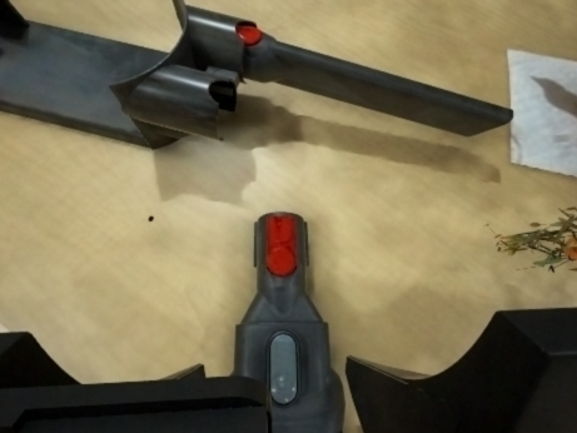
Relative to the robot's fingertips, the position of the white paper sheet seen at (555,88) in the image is higher.
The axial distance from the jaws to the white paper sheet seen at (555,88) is 20.0 centimeters.
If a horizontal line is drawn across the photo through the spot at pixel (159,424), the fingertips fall above it.
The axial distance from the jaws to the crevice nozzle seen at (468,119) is 12.9 centimeters.
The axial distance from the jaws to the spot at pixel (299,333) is 2.7 centimeters.
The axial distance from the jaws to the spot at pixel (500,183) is 13.0 centimeters.
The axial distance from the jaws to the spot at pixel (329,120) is 17.8 centimeters.
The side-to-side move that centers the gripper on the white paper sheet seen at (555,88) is 28.8 centimeters to the right.
